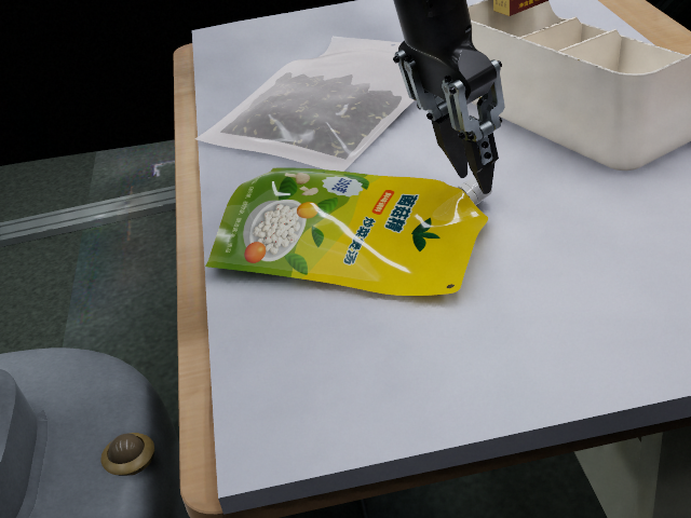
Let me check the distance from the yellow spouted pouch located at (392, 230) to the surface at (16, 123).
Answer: Around 180.3 centimetres
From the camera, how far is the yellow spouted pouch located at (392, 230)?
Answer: Around 68.3 centimetres
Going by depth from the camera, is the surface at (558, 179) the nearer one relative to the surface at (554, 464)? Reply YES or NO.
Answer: YES
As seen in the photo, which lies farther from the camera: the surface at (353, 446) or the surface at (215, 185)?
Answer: The surface at (215, 185)
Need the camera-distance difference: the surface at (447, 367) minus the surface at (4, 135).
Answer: Around -167.6 centimetres
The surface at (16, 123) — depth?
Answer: Around 222.3 centimetres
